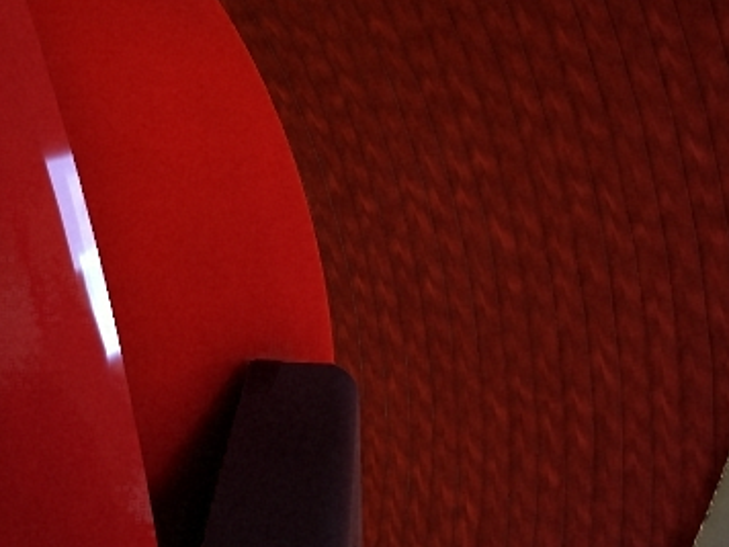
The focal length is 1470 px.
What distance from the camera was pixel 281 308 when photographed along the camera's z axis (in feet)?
0.323

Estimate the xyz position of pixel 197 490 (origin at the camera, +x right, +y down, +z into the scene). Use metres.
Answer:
(-0.010, 0.013, 0.086)

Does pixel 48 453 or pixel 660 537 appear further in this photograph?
pixel 660 537

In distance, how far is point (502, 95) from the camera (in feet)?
0.570

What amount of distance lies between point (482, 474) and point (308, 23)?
6.4 centimetres

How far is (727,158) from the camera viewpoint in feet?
0.500

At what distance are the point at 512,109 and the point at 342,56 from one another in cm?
3.0

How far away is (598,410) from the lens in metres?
0.174

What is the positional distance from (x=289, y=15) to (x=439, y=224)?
0.121 feet

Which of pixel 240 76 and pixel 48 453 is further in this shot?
pixel 240 76

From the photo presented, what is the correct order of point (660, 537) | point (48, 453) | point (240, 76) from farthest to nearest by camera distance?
point (660, 537) → point (240, 76) → point (48, 453)

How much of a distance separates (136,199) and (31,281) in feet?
0.103

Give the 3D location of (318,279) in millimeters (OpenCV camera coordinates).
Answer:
(-3, 0, 106)

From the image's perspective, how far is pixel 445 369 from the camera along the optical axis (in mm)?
193

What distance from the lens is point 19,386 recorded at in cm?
5.3

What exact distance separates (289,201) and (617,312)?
0.244ft

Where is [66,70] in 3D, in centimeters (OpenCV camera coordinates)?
(-1.7, -1.1, 8.2)

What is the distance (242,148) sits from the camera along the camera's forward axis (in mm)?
99

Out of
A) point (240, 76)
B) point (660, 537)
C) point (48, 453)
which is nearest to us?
point (48, 453)

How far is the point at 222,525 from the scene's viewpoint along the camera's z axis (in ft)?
0.229

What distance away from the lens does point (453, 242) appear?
0.186 m
